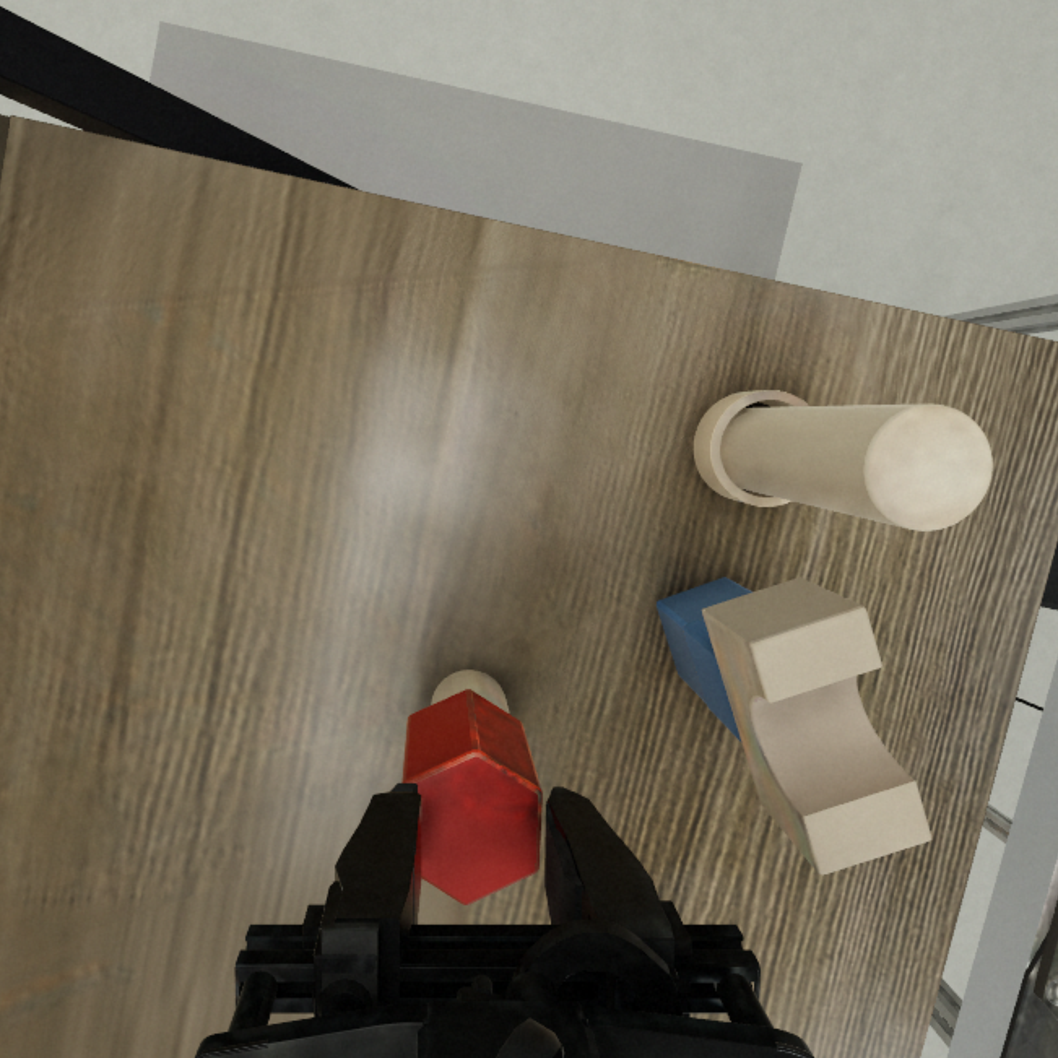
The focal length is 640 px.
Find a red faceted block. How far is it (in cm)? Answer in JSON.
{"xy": [454, 756], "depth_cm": 17.2}
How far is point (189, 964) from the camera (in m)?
0.247
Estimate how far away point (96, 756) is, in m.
0.241
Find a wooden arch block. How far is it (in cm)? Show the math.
Pixel: (803, 782)
Edge pixels: (742, 747), (864, 710)
Span in pixels = sqrt((864 - 742)^2 + (747 - 710)^2) = 127 px
Actual span: about 3.3 cm
Depth = focal length * actual span / span in pixels = 640 * 3.3 / 127 = 16.6 cm
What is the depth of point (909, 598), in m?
0.241
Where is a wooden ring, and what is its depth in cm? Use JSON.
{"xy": [707, 452], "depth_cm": 22.3}
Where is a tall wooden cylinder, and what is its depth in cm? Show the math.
Pixel: (758, 450)
Edge pixels: (726, 471), (992, 465)
Span in pixels = sqrt((992 - 726)^2 + (471 - 465)^2) = 266 px
Actual span: about 7.4 cm
Depth = focal length * actual span / span in pixels = 640 * 7.4 / 266 = 17.8 cm
